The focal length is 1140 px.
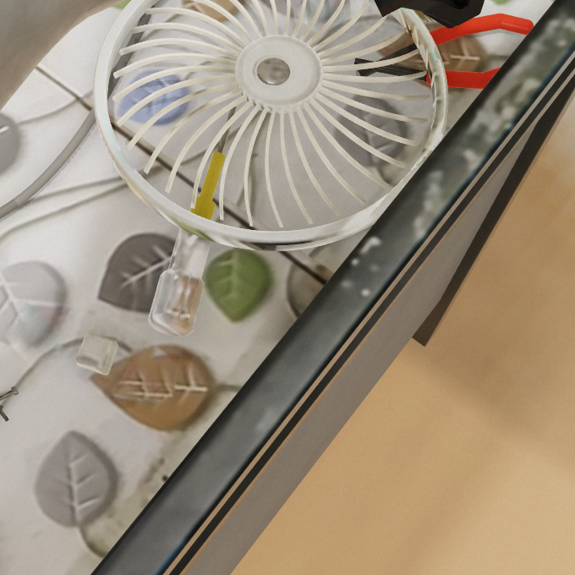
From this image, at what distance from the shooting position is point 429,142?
0.608m

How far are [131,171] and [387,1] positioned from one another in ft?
0.609

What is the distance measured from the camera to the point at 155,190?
58.8 centimetres

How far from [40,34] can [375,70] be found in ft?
1.235

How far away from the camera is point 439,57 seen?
2.073 feet

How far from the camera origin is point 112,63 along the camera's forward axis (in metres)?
0.631

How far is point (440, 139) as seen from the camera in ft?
2.004

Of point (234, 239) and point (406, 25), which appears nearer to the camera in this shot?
point (234, 239)

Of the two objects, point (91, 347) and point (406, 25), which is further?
point (406, 25)

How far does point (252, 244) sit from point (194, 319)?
48 mm

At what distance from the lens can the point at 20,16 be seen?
27.8 centimetres

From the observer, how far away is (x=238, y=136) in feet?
1.946

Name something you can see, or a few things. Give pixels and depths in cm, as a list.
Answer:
- white fan cage (297, 66): 61.0 cm
- little white block (106, 349): 57.7 cm

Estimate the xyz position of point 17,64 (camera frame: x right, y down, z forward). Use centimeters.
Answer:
(-6.8, -5.6, 28.7)

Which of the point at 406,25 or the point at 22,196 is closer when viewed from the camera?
the point at 22,196

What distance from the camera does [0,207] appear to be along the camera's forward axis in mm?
605

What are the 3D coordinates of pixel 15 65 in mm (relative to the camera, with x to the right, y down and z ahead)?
(-68, -56, 286)

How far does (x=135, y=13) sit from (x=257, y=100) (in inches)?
3.76
